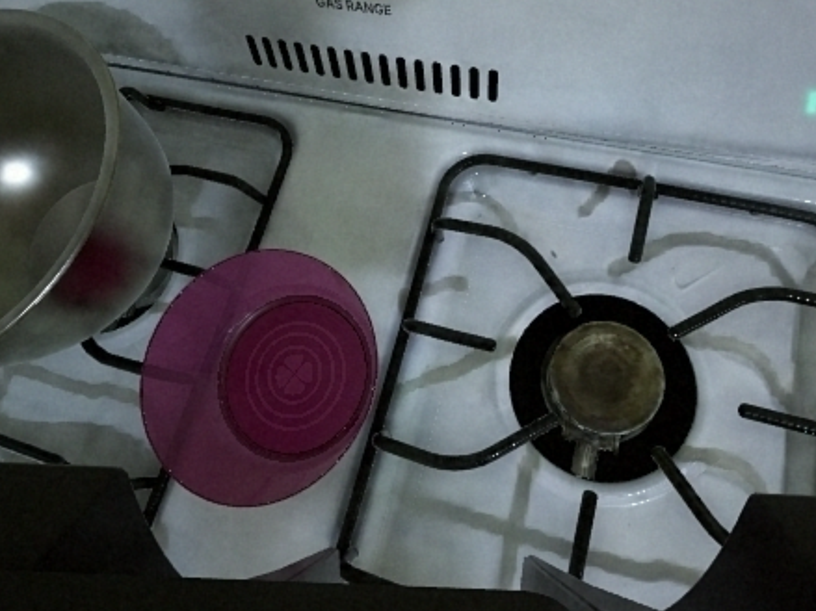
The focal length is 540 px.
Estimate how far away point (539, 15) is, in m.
0.26
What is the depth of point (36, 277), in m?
0.31
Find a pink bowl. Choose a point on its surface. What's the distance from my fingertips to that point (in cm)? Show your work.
Where the fingertips would meet: pixel (430, 565), depth ≈ 14.4 cm
Pink bowl: pixel (268, 377), depth ≈ 30.2 cm
Forward = object depth - fingertip depth = 30.2 - 14.4 = 15.8 cm
Right of the fingertips ≈ -9.6 cm
Down from the fingertips ≈ -1.1 cm
Straight-line distance = √(forward² + right² + down²) = √(15.8² + (-9.6)² + (-1.1)²) = 18.5 cm
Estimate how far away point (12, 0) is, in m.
0.36
